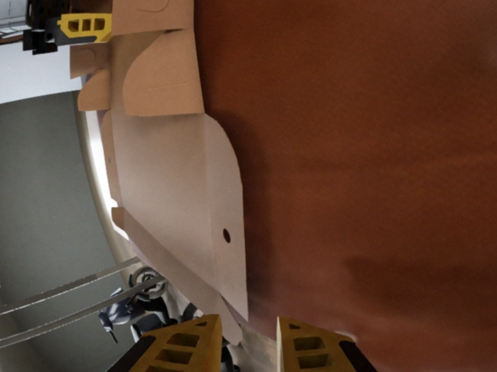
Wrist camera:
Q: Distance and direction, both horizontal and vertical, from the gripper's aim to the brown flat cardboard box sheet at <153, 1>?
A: Left by 4.7 cm / up by 15.1 cm
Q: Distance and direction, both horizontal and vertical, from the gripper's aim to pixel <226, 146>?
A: Left by 1.1 cm / up by 7.8 cm
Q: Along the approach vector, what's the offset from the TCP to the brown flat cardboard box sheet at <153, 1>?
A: 2.8 cm
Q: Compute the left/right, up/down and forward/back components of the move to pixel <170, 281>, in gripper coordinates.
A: Left by 7.9 cm / down by 5.8 cm / forward by 9.8 cm
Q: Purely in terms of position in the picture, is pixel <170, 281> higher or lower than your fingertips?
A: Higher
